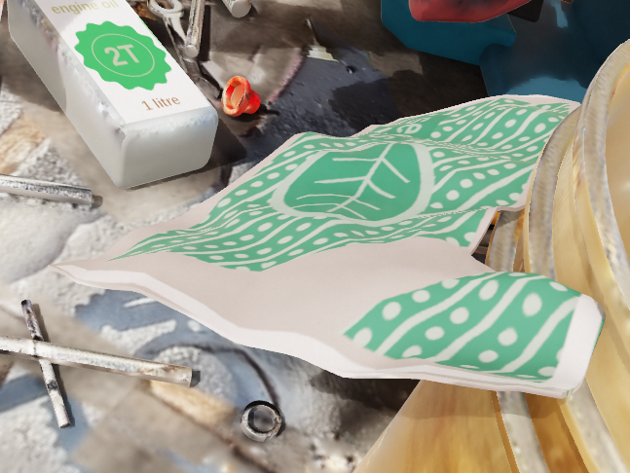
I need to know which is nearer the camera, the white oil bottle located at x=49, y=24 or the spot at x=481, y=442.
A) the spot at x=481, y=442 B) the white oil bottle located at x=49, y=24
A
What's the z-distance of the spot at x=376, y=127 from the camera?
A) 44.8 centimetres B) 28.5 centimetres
B
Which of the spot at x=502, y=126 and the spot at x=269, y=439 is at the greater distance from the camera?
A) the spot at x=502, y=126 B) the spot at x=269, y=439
B
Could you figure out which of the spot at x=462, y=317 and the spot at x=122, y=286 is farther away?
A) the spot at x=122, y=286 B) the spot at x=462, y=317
A
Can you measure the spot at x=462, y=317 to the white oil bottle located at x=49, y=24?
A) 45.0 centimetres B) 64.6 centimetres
A
